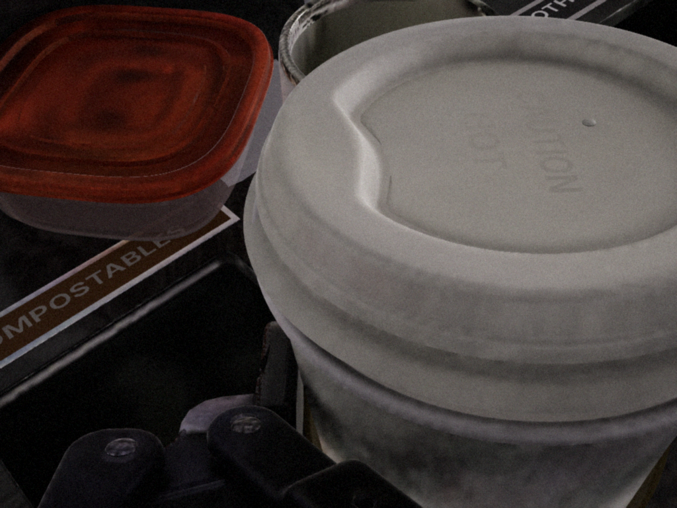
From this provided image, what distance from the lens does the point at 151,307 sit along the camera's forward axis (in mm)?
388

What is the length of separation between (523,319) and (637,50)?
0.069 metres

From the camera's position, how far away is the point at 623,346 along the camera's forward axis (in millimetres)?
95

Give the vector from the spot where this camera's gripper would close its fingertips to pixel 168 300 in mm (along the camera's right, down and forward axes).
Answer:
(-119, 5, 218)

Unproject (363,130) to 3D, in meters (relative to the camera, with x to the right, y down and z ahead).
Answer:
(0.004, -0.021, 0.130)

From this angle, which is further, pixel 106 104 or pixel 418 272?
pixel 106 104

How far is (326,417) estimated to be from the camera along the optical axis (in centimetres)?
13.6

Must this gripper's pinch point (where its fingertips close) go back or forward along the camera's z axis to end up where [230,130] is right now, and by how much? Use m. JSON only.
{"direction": "forward", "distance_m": 0.202}

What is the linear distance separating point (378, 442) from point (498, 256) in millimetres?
41

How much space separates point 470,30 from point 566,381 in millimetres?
76

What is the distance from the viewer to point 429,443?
0.373ft

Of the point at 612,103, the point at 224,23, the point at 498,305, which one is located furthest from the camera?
the point at 224,23

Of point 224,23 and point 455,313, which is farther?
point 224,23

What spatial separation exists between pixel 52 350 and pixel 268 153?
27.6 centimetres

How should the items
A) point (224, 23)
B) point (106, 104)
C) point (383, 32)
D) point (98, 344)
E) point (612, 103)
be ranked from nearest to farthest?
point (612, 103) < point (383, 32) < point (98, 344) < point (106, 104) < point (224, 23)

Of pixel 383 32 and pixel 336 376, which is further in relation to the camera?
pixel 383 32

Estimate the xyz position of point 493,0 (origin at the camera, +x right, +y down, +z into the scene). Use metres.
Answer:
(0.115, -0.187, 0.566)

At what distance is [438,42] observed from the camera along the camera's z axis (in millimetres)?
145

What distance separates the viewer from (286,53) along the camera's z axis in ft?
0.970

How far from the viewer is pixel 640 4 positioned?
573mm

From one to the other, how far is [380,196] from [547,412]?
1.57 inches

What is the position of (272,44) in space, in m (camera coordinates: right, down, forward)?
(-0.046, -0.146, 0.533)

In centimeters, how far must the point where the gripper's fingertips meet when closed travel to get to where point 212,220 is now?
26.4

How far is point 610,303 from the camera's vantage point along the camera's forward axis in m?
0.093

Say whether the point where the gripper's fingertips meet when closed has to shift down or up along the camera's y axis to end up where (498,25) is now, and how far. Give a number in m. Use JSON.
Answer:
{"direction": "up", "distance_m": 0.064}

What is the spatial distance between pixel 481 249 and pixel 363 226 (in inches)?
0.64

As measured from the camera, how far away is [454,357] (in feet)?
0.329
